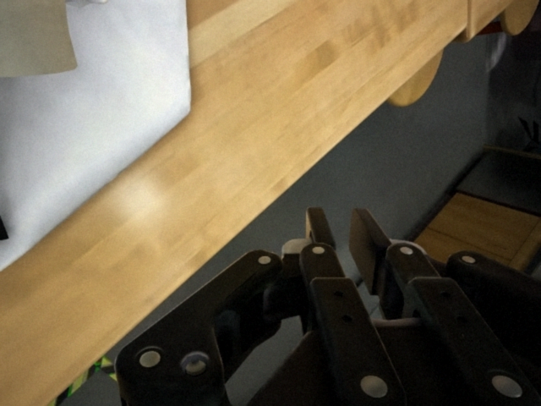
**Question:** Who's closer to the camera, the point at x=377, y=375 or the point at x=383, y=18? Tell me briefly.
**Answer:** That's the point at x=377, y=375.

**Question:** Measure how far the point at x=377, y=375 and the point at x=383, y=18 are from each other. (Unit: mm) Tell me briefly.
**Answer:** Just about 474 millimeters.

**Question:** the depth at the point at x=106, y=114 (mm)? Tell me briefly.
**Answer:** The depth is 262 millimeters.

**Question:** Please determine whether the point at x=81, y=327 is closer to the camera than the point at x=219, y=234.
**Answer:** Yes.

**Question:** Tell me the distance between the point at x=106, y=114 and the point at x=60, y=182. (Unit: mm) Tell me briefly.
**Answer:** About 57 millimeters, straight-line.

